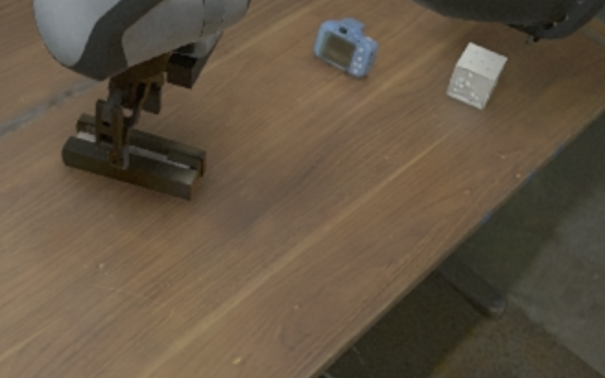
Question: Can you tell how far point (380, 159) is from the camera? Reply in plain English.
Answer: About 105.3 cm from the camera.

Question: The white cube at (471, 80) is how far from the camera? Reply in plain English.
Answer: The depth is 111.8 cm.

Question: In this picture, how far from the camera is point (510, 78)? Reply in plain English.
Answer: Estimated at 119.0 cm.

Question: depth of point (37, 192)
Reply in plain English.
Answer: About 94.4 cm.

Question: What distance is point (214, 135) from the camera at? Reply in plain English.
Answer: I'd estimate 104.0 cm.

